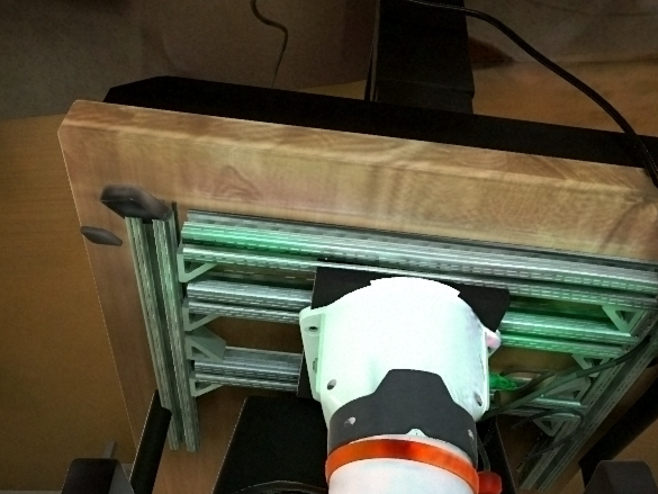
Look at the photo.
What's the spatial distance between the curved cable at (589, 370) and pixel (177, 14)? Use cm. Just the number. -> 98.0
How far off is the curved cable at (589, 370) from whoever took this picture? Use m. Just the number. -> 0.614
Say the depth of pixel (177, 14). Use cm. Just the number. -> 123.8
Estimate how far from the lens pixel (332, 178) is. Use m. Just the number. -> 0.545
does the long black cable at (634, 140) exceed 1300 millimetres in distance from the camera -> nope
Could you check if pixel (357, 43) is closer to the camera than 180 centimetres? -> yep
